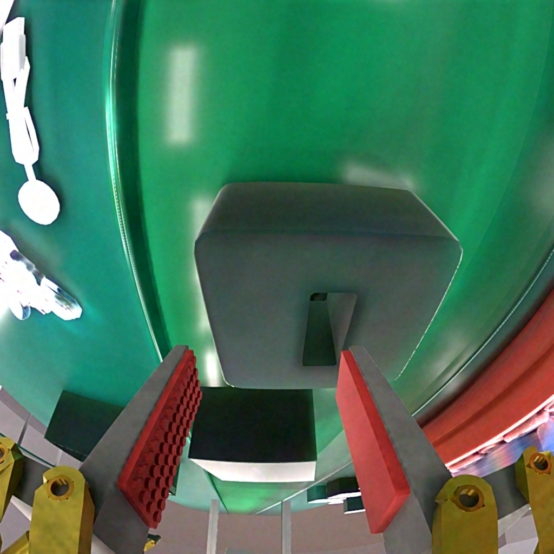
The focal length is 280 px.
Depth-wise, point 551,259 exceeds the dark slotted insert near 391,301 by 0.04 metres.
The distance from the camera to the white watch charger near 37,205 is 0.11 metres.
The difference in camera distance, point 470,305 minus point 2,256, is 0.06 metres.
The distance from the camera to point 499,160 is 0.11 metres.
Point 197,46 sits 0.09 metres from the camera.
Looking through the camera, point 33,110 is about 0.08 metres away.
The estimated depth of point 480,127 from the camera is 0.10 metres.
The vector from the dark slotted insert near 391,301 to the white watch charger near 37,205 has a length of 0.18 metres.
